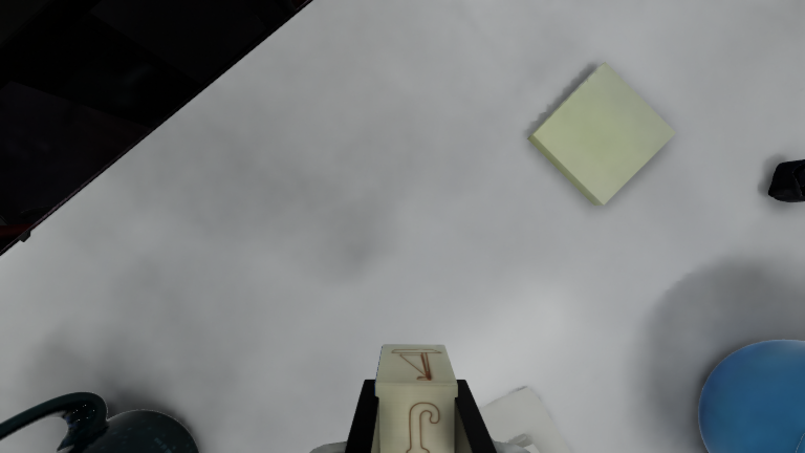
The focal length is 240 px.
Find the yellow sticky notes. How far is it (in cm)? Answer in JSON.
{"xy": [607, 152], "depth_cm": 18.5}
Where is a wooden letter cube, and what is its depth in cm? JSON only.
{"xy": [407, 386], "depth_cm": 8.6}
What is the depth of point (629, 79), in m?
0.19
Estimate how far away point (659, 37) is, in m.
0.19
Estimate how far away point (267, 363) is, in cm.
19.7
